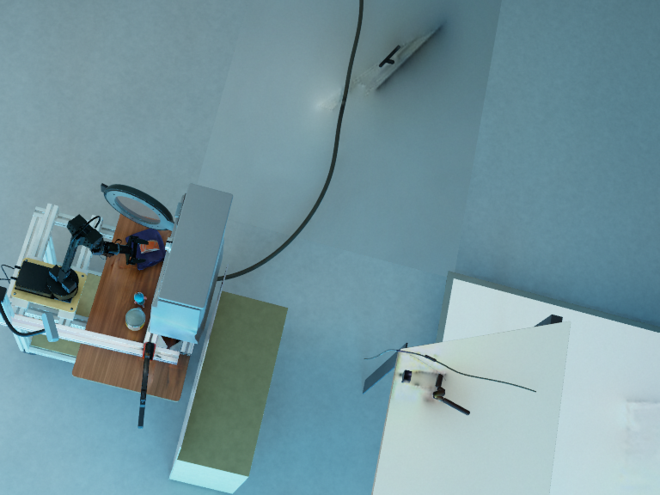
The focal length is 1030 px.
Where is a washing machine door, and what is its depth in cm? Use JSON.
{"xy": [147, 213], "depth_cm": 343.5}
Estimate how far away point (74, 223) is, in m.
3.167
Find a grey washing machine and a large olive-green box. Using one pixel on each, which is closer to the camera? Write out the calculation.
Grey washing machine: at (202, 248), depth ≈ 314.8 cm
Large olive-green box: at (233, 369), depth ≈ 369.1 cm
Depths: 314.8 < 369.1
Closer: grey washing machine
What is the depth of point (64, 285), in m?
3.344
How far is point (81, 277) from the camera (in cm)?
348.9
